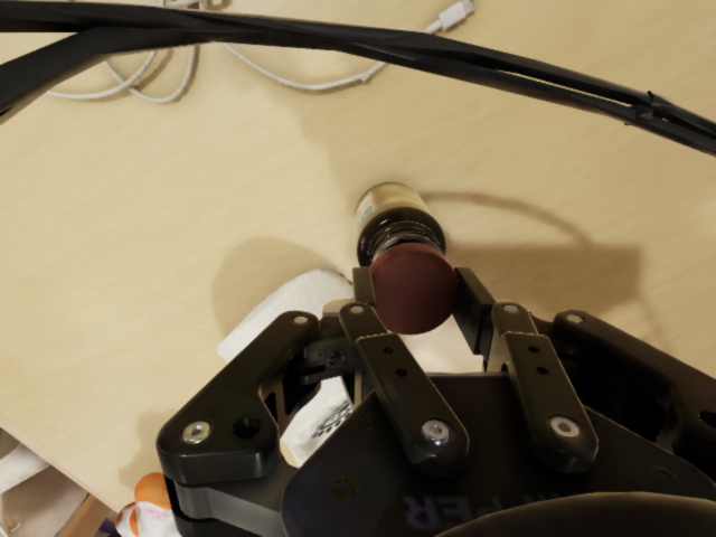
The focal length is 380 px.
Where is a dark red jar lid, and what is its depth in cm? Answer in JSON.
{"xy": [413, 299], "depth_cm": 16.2}
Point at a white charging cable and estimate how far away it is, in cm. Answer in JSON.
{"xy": [180, 87], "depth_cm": 21.7}
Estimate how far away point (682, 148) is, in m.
0.244
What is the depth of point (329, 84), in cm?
21.6
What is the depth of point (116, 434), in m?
0.333
